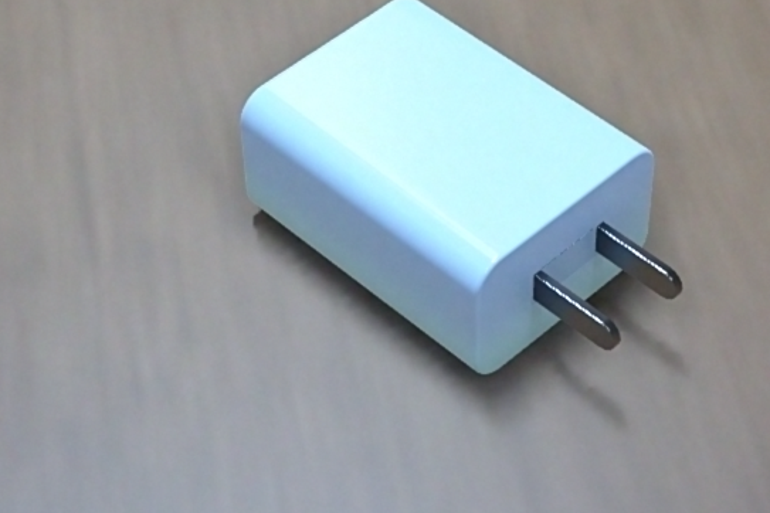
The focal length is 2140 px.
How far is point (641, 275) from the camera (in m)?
0.294
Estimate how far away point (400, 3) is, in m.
0.317
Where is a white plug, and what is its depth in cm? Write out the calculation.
Location: (465, 139)
Edge pixels: (299, 61), (599, 288)
Apparent span = sqrt((599 - 299)^2 + (288 - 61)^2) = 376 px
Real span: about 5.4 cm
Depth = focal length * real span / apparent span = 2140 * 5.4 / 376 = 30.7 cm
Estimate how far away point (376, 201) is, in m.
0.290
